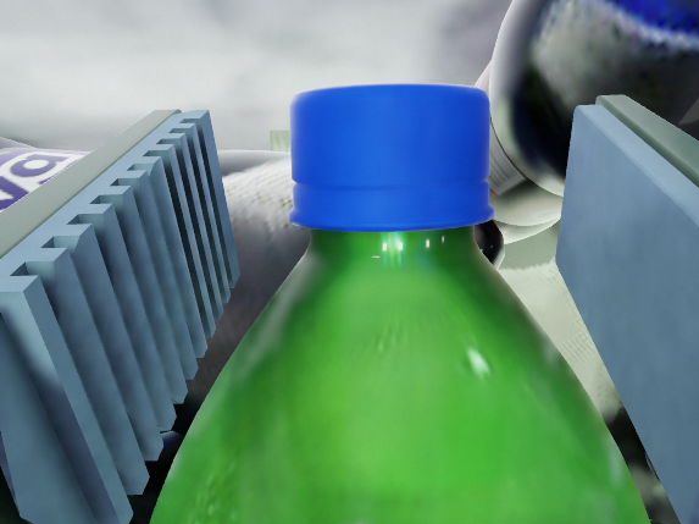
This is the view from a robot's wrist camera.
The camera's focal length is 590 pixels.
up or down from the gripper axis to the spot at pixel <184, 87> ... Down
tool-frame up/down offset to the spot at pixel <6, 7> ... 1.4 cm up
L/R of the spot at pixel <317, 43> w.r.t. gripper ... Left
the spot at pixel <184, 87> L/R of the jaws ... Left
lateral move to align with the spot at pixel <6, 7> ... 9.5 cm to the left
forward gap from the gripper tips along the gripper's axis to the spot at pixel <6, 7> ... 8.4 cm
